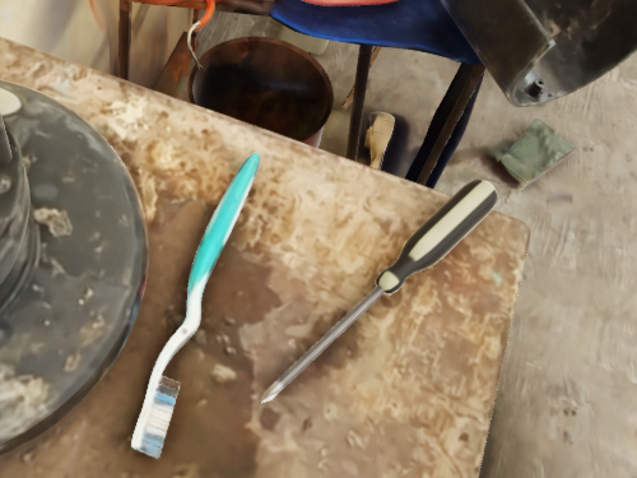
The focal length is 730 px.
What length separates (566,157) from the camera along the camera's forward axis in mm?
1454

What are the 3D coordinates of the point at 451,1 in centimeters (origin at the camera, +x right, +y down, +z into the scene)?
(11.7, -21.6, 70.9)

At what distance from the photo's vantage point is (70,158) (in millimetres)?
399

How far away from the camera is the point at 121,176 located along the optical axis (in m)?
0.404

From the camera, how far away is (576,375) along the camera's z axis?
1.264 metres

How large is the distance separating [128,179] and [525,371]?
0.981 m

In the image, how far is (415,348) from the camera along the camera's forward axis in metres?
0.407

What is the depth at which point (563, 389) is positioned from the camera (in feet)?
4.096

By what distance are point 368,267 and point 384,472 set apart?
4.45 inches

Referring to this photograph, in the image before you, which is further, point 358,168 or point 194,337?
point 358,168

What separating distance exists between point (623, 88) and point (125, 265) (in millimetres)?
1413

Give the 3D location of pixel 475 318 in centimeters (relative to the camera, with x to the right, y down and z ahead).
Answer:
(8.4, 4.4, 42.2)

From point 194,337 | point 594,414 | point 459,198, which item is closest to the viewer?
point 194,337

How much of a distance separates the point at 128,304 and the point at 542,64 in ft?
1.708

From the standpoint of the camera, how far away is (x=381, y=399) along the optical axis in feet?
1.278

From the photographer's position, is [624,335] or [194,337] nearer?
[194,337]

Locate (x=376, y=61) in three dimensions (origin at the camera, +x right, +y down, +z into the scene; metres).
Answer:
(0.107, -0.348, 1.498)

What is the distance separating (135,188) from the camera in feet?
1.348

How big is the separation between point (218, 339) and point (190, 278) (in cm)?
3.6

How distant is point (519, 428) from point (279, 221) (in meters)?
0.896

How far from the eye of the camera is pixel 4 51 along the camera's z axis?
0.446m

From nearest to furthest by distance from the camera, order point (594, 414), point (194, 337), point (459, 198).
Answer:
point (194, 337), point (459, 198), point (594, 414)
